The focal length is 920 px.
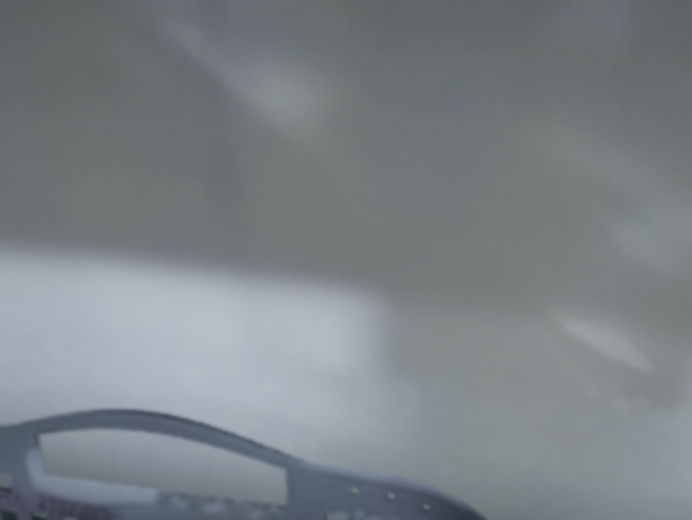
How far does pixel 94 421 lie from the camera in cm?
30.4

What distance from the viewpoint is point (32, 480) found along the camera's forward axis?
1.047 feet

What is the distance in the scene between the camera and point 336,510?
0.298 metres

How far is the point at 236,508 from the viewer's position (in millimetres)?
306

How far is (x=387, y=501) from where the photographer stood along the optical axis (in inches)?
11.54

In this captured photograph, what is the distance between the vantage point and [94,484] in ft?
1.032
